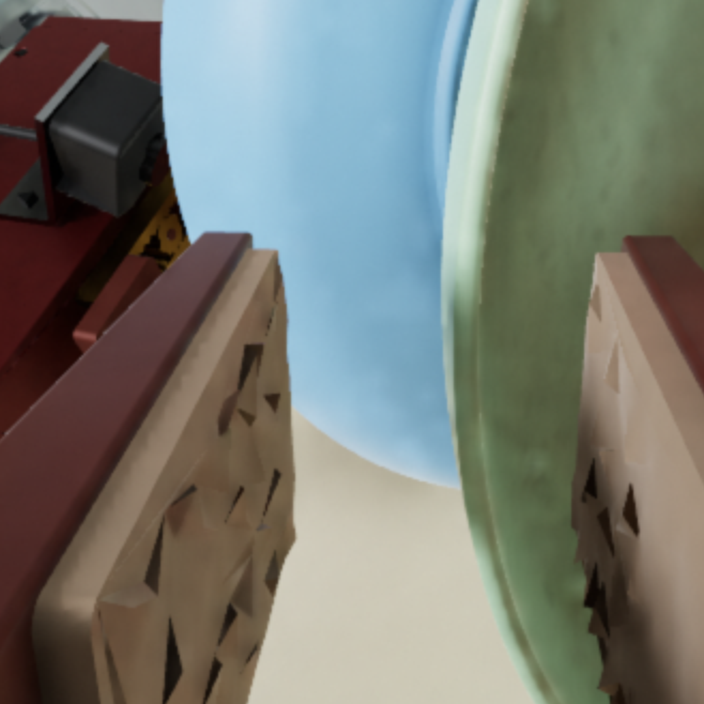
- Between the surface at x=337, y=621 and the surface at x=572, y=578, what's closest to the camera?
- That's the surface at x=572, y=578.
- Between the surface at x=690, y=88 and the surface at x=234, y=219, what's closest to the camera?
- That's the surface at x=690, y=88.
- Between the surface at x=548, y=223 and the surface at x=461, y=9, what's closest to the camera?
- That's the surface at x=548, y=223.
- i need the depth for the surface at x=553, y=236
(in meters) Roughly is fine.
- About 0.11 m.
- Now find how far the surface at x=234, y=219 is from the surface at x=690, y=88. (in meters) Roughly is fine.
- Best guess: 0.08 m.
